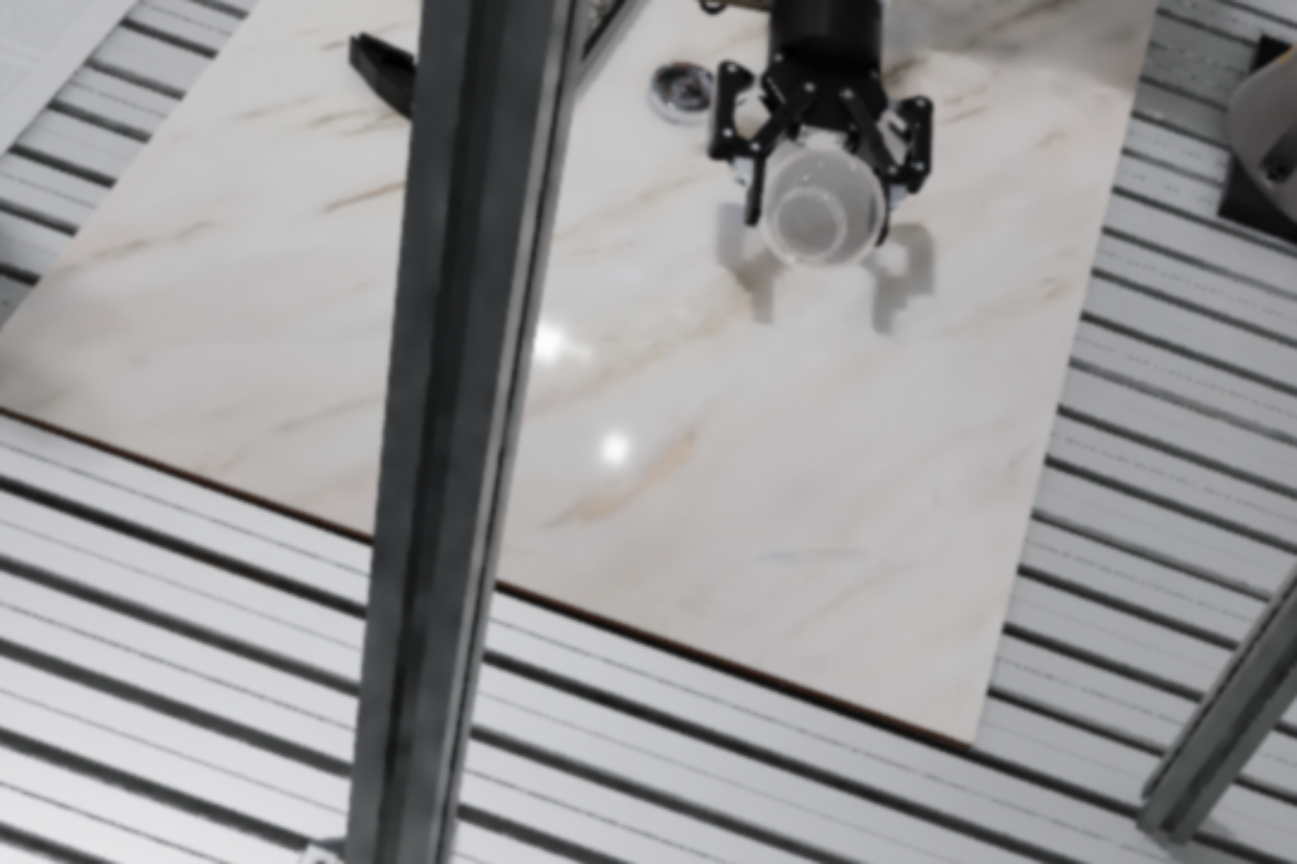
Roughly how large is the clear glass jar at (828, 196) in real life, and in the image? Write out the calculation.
True size ~ 7.6 cm
Edges: (793, 267), (849, 155)
Size in pixels = sqrt((849 - 793)**2 + (267 - 155)**2) = 125 px
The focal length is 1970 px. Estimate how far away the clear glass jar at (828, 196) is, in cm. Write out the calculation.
Distance from the camera = focal length * true size / size in pixels = 1970 * 7.6 / 125 = 119.8 cm
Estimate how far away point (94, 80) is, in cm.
127.8
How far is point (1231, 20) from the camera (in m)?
1.61
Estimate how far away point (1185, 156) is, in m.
1.48
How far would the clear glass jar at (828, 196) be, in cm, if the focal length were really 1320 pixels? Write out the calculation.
Distance from the camera = focal length * true size / size in pixels = 1320 * 7.6 / 125 = 80.3 cm
